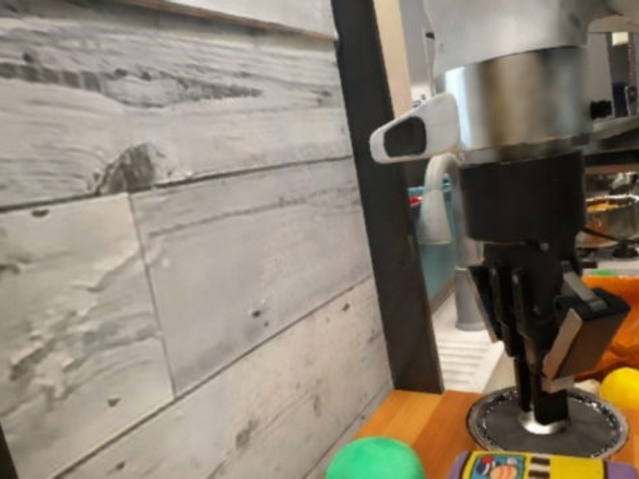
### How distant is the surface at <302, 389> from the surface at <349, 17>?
About 0.305 m.

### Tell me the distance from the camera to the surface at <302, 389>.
Around 0.350 m.

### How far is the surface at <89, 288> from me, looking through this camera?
That's 0.225 m.

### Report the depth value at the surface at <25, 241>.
Approximately 0.204 m.

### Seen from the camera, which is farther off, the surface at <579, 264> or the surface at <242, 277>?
It's the surface at <242, 277>.

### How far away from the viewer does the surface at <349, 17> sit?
Depth: 0.409 m.

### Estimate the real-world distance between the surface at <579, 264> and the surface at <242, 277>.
Just about 0.200 m.

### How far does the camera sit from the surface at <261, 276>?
Around 0.322 m.

